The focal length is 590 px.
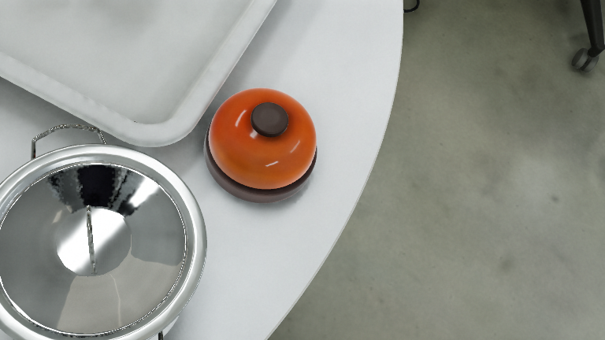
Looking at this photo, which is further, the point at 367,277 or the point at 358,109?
the point at 367,277

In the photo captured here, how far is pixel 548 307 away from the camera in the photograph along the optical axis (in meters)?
1.190

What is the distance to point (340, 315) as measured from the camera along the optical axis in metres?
1.088

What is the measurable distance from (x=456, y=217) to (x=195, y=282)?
1.035 meters

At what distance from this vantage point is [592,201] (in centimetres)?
132.9

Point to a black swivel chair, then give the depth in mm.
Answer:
(593, 16), 1437 mm

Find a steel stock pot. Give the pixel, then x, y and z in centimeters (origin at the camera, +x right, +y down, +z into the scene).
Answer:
(38, 138), at (-12.9, -1.6, 28.7)

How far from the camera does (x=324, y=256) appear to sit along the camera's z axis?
0.357m

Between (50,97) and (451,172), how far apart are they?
105.9 centimetres

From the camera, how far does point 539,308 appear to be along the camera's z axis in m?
1.184

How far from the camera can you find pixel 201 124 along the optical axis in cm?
37.8

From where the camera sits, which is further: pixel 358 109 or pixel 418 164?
pixel 418 164

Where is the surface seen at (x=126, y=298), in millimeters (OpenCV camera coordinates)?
(-77, 56, 258)

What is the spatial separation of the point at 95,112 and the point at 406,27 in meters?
1.206

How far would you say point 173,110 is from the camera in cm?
37.0

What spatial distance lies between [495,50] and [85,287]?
138.1 centimetres

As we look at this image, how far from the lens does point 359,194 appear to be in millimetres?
382

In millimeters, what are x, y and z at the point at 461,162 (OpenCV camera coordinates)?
(348, -16, 1296)

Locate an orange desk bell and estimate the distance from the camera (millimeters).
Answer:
[271, 136], 337 millimeters

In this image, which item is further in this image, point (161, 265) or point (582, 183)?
point (582, 183)
